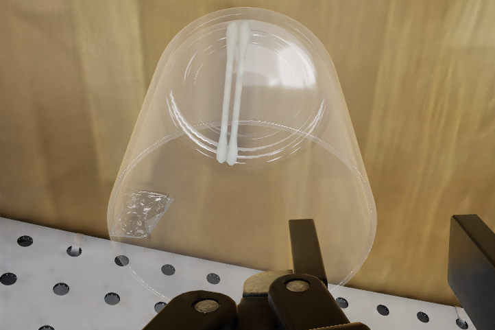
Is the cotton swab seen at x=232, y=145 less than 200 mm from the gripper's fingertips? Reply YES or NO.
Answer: YES
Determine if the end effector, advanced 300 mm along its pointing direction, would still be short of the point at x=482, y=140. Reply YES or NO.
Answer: NO
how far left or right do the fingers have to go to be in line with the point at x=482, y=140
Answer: right by 75 mm
